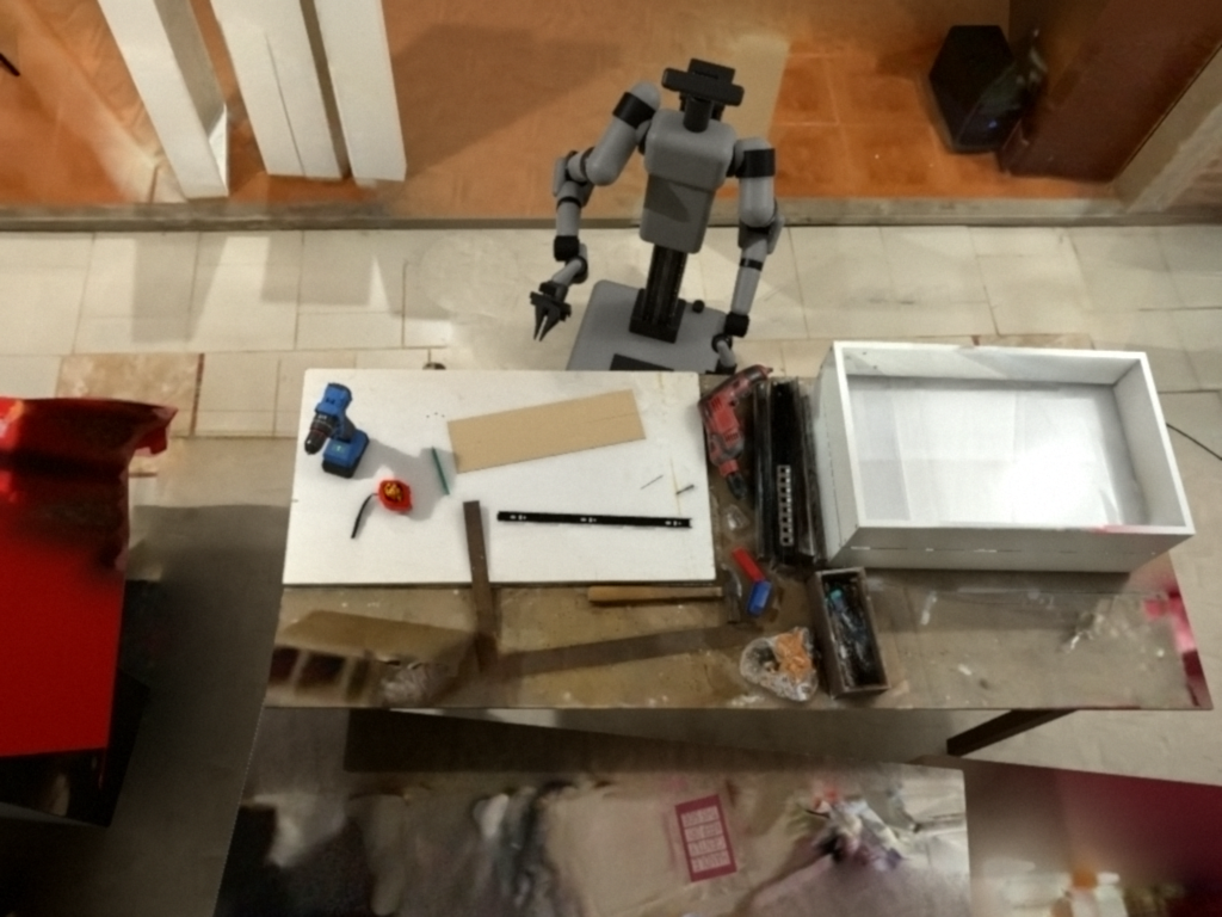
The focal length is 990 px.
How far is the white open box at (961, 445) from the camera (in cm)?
221.4
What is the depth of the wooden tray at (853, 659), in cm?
210.8
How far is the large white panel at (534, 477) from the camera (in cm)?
227.5
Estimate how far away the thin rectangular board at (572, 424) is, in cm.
236.2
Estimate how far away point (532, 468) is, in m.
2.298
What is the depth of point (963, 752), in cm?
284.2
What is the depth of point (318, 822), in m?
2.135
